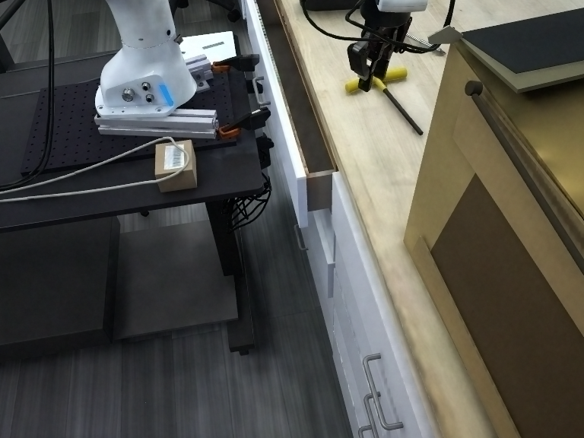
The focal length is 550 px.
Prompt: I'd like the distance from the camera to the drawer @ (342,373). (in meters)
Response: 1.371m.

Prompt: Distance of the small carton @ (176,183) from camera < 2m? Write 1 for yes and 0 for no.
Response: 1

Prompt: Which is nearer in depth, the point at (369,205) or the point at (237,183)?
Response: The point at (369,205).

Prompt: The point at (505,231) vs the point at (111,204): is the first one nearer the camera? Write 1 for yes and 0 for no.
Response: 1

